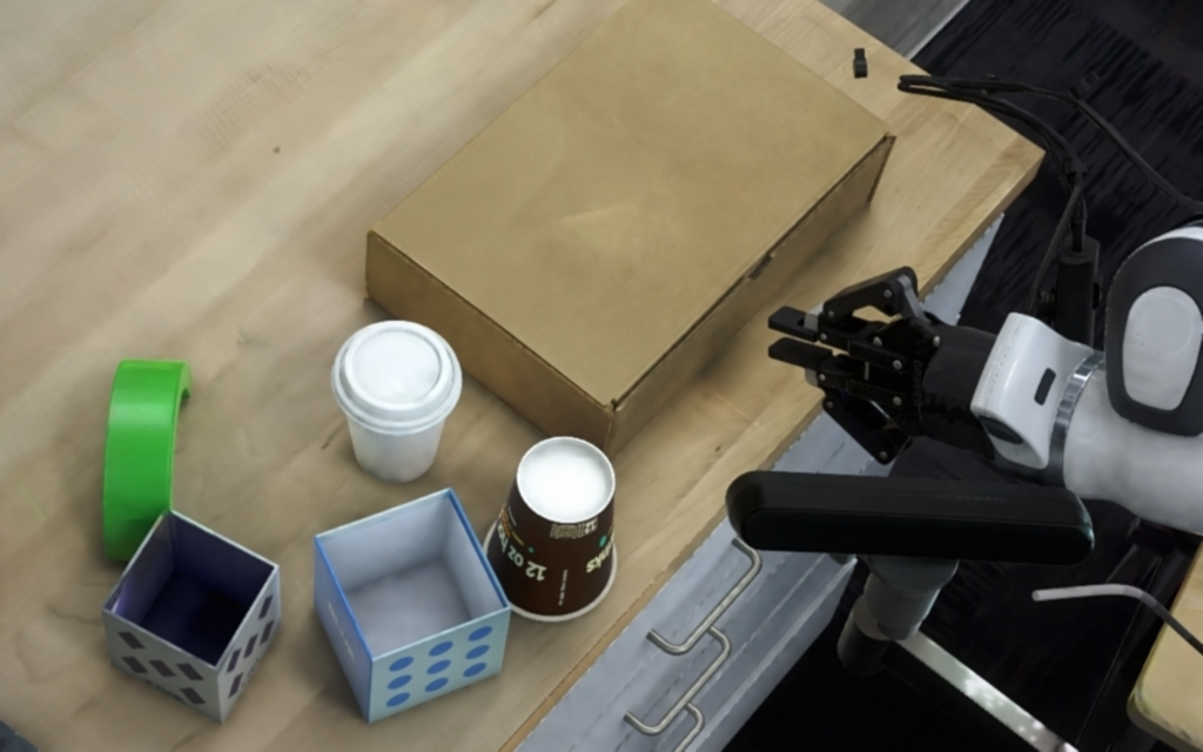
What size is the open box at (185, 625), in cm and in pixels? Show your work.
Physical span ≈ 10.7 cm
Edges: (152, 687), (231, 540)
Span in pixels = √((231 - 152)² + (687 - 540)²) = 167 px
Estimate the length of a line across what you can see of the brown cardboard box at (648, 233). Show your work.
Physical span ≈ 22.4 cm
Edges: (515, 100), (742, 327)
Span in pixels = √((742 - 515)² + (327 - 100)²) = 321 px
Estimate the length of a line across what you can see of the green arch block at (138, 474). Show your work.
Physical span ≈ 13.1 cm
Edges: (126, 560), (155, 359)
Span in pixels = √((155 - 126)² + (560 - 359)²) = 203 px
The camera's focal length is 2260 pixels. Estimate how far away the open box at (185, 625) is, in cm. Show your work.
Distance = focal length · physical span / span in pixels = 2260 · 10.7 / 167 = 144.8 cm
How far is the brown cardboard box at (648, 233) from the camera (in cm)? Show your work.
Distance = focal length · physical span / span in pixels = 2260 · 22.4 / 321 = 157.7 cm
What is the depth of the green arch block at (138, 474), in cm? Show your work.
Distance = focal length · physical span / span in pixels = 2260 · 13.1 / 203 = 145.8 cm
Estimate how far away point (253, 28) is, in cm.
169.6
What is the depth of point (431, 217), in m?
1.516
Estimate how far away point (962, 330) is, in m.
1.389
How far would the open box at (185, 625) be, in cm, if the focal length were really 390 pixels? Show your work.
Distance = focal length · physical span / span in pixels = 390 · 10.7 / 167 = 25.0 cm
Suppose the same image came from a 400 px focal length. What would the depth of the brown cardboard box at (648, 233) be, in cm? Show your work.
Distance = focal length · physical span / span in pixels = 400 · 22.4 / 321 = 27.9 cm
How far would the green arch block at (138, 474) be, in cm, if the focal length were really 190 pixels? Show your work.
Distance = focal length · physical span / span in pixels = 190 · 13.1 / 203 = 12.3 cm
